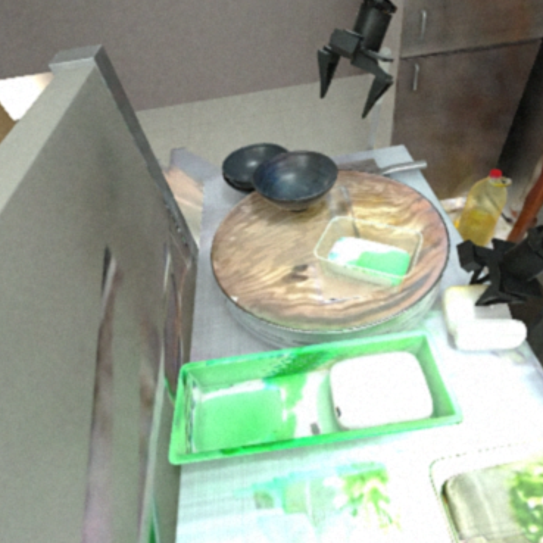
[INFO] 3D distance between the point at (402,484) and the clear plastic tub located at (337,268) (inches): 13.5
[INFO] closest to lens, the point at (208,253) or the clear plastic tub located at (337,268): clear plastic tub located at (337,268)
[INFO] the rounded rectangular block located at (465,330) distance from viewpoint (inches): 21.3
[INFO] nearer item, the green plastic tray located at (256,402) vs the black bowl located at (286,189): green plastic tray
